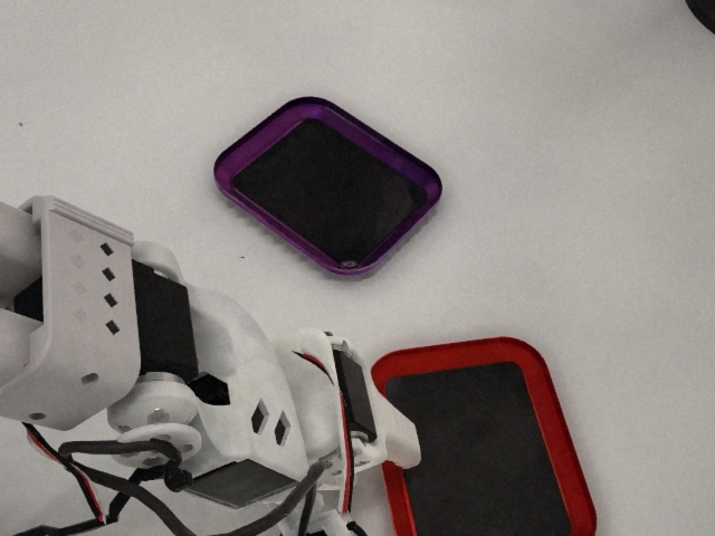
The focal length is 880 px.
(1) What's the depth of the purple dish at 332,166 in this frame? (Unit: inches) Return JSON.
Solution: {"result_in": 19.3}
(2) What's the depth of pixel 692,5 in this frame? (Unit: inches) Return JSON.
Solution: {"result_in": 23.0}
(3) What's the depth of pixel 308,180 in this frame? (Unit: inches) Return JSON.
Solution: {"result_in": 19.0}
